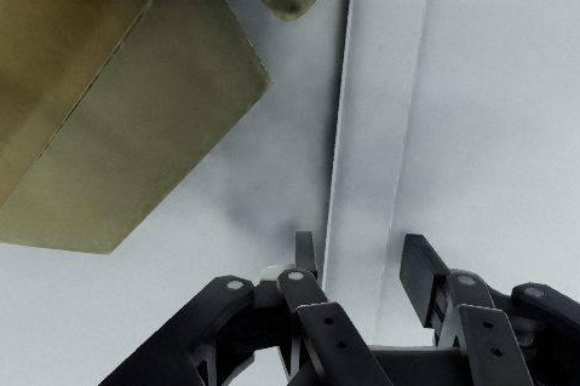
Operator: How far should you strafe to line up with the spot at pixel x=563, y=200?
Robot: 8.6 centimeters right
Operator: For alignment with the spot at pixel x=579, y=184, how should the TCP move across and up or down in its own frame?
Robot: 9.1 centimeters right, 2.7 centimeters up
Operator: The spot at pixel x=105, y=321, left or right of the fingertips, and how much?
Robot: 12.0 centimeters left
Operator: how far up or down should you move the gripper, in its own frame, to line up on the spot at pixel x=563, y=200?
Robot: 2.1 centimeters up
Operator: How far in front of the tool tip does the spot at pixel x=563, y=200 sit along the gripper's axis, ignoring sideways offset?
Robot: 0.5 centimeters
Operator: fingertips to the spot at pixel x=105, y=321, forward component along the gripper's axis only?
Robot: 1.5 centimeters
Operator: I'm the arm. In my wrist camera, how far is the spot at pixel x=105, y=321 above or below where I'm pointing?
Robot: 4.5 centimeters down
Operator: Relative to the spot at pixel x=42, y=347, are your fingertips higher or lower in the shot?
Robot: higher
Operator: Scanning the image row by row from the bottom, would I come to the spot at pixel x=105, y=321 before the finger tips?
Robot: yes
